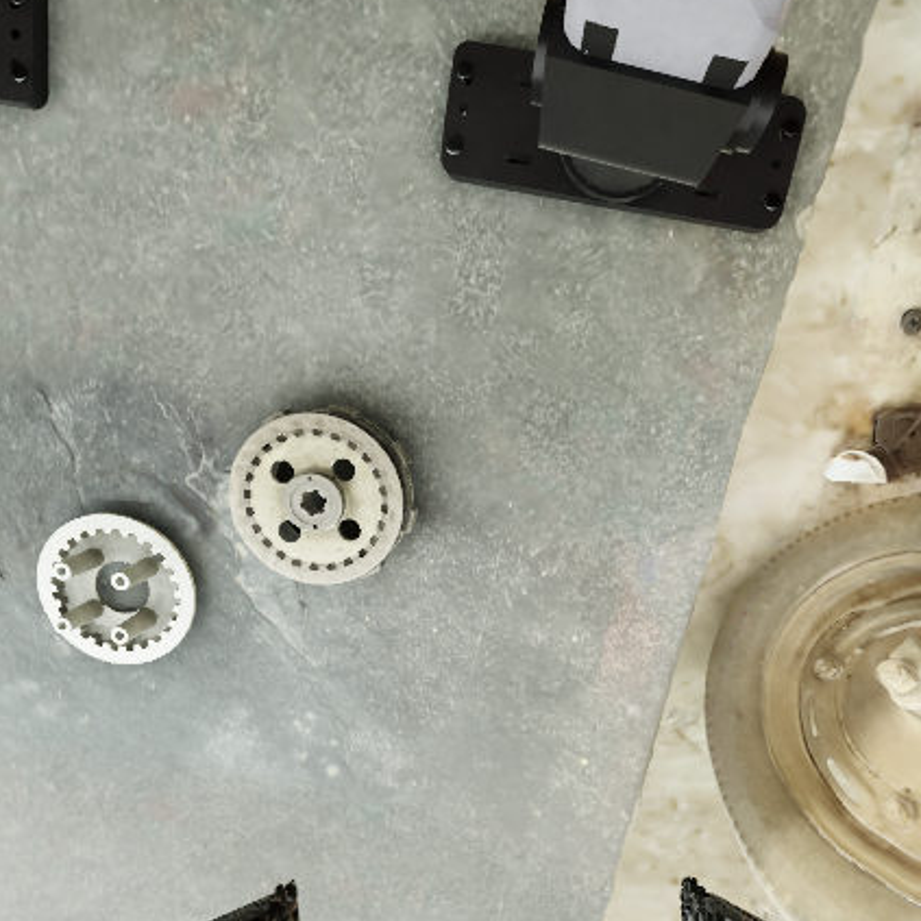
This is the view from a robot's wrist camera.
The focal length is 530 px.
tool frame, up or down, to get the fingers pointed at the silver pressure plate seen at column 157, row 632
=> up
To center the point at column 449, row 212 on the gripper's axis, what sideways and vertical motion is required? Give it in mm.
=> left 36, up 284
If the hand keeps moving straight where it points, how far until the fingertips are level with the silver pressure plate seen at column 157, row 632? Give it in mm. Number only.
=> 248
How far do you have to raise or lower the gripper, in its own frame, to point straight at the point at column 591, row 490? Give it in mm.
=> up 118
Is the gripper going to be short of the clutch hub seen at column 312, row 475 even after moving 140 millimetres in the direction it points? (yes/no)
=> yes
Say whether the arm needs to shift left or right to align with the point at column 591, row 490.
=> right
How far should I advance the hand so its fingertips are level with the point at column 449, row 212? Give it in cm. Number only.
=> 16.2
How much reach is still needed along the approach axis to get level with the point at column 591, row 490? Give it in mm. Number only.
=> 210
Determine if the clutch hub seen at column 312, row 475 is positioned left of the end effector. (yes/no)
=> yes
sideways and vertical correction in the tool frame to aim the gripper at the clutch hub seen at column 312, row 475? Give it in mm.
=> left 121, up 125
